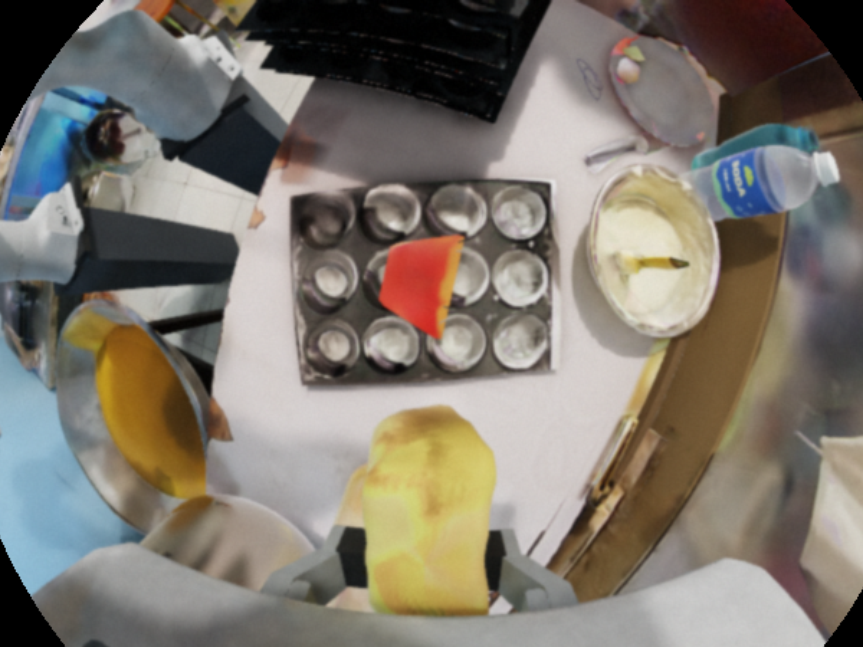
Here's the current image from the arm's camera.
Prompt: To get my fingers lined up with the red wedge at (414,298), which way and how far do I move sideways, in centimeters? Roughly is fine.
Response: left 3

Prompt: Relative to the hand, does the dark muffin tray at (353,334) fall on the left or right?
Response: left

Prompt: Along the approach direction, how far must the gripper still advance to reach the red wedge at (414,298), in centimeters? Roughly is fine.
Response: 30

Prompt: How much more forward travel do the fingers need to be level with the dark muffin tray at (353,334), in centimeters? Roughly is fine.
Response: 30

